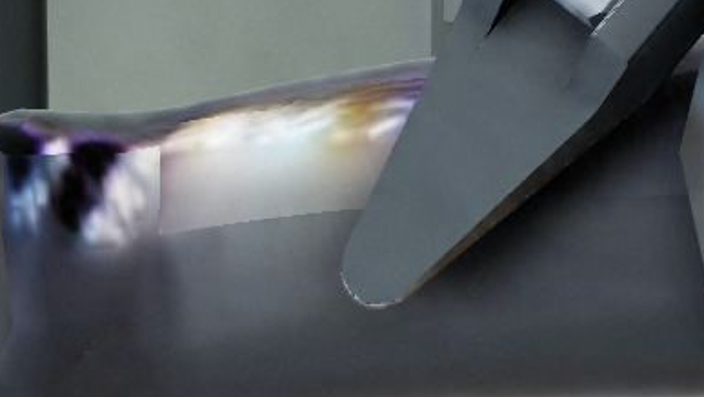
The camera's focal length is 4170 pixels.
Please report the distance between the lens and the spot at pixel (624, 206). (in cm) Answer in JSON.
=> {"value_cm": 42.8}
Find the depth of the spot at pixel (221, 372). (in cm) Answer in JSON.
=> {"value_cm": 43.8}
What's the camera's distance to the spot at pixel (62, 295)? (in cm) Answer in JSON.
=> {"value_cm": 42.8}
ok so the spot at pixel (619, 226) and the spot at pixel (20, 66), which one is further away from the camera in this shot
Answer in JSON.
=> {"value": "spot at pixel (20, 66)"}
